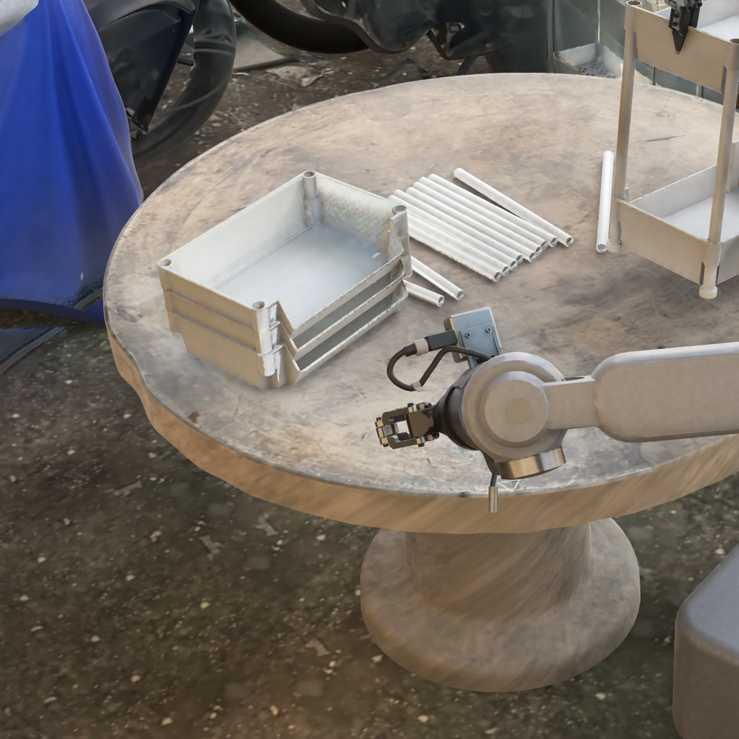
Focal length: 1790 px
Query: How far is the point at (443,538) from me, looking through this camera?
[A] 4.03 m
[B] 10.37 m
[C] 2.51 m
[D] 6.46 m
Result: [C] 2.51 m
Query: Estimate depth: the point at (641,9).
[A] 3.78 m
[B] 2.05 m
Result: [B] 2.05 m
Query: Distance between the point at (458,211) and the point at (725,577) please
[A] 0.23 m
[B] 0.37 m
[C] 0.60 m
[D] 0.15 m
Result: [C] 0.60 m
Query: What is the depth value of the upright rod @ (715,211)?
[A] 2.97 m
[B] 2.08 m
[C] 1.46 m
Result: [B] 2.08 m
Query: I want to know how far the point at (693,685) is from the camera.
[A] 2.28 m
[B] 0.92 m
[C] 1.45 m
Result: [A] 2.28 m
